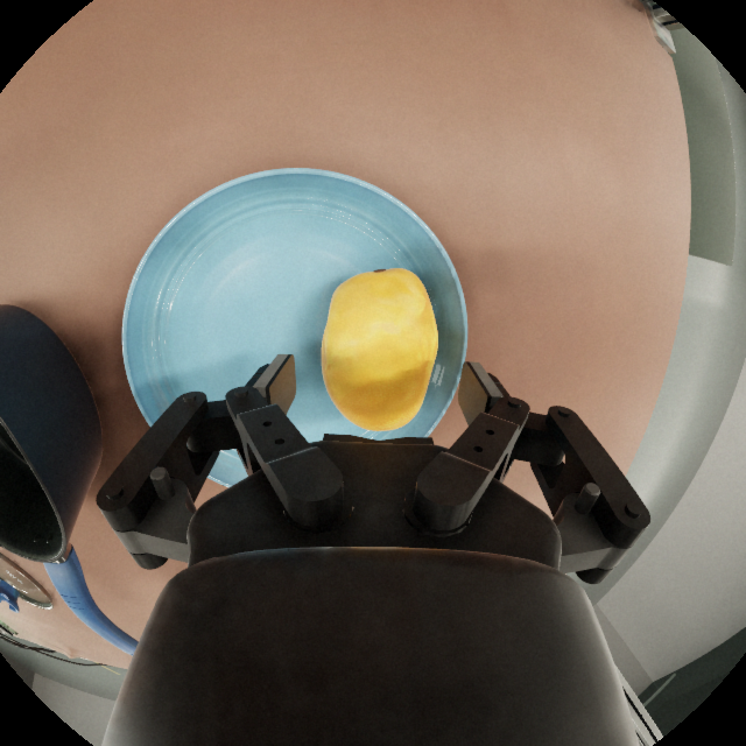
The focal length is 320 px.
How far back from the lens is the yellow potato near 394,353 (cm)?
15

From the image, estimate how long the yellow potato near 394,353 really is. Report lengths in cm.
8

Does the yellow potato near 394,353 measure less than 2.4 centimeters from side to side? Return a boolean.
false

